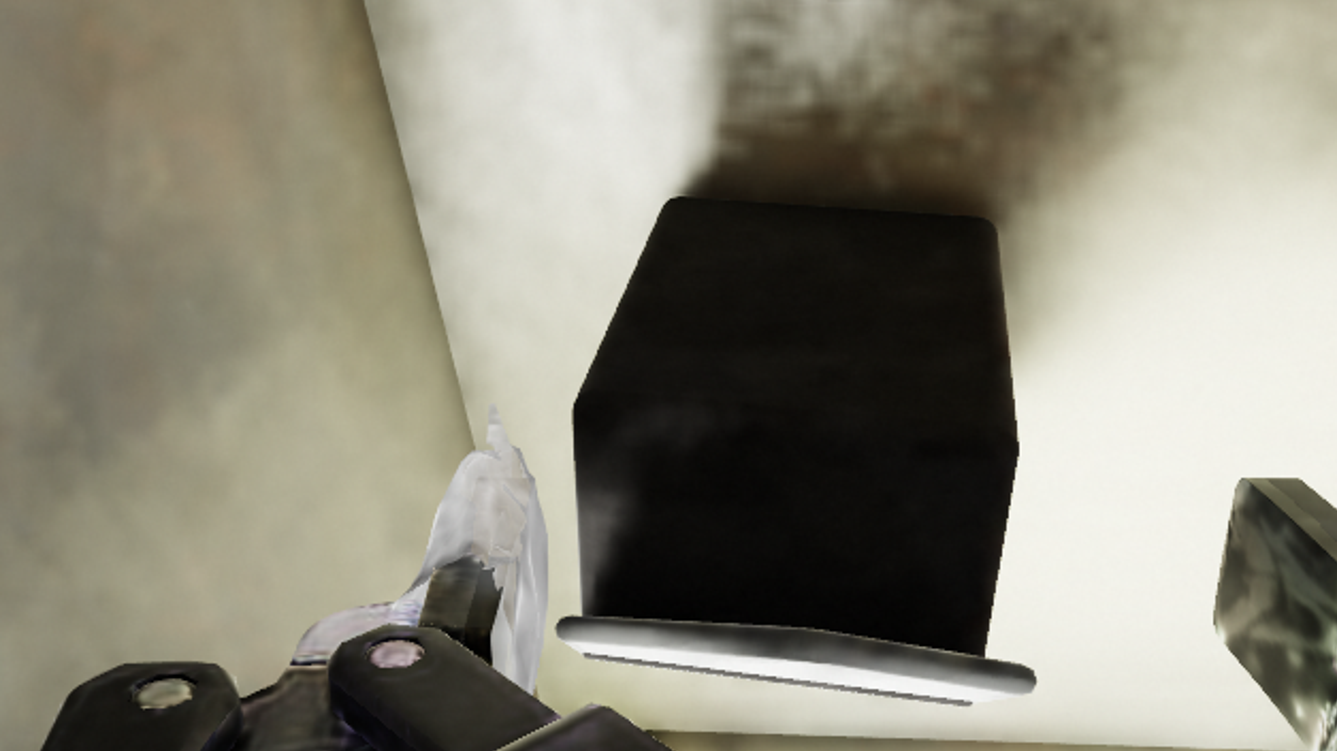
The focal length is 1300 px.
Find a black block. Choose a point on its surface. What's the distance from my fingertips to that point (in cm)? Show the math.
Where the fingertips would meet: at (862, 511), depth ~ 17.4 cm
Black block: at (770, 523), depth ~ 18.2 cm
Forward = object depth - fingertip depth = 18.2 - 17.4 = 0.8 cm
Right of the fingertips ~ -1.1 cm
Down from the fingertips ~ 0.2 cm
Total distance = sqrt(forward**2 + right**2 + down**2) = sqrt(0.8**2 + (-1.1)**2 + 0.2**2) = 1.4 cm
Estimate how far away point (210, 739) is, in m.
0.104
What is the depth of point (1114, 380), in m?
0.245
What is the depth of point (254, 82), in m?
0.197
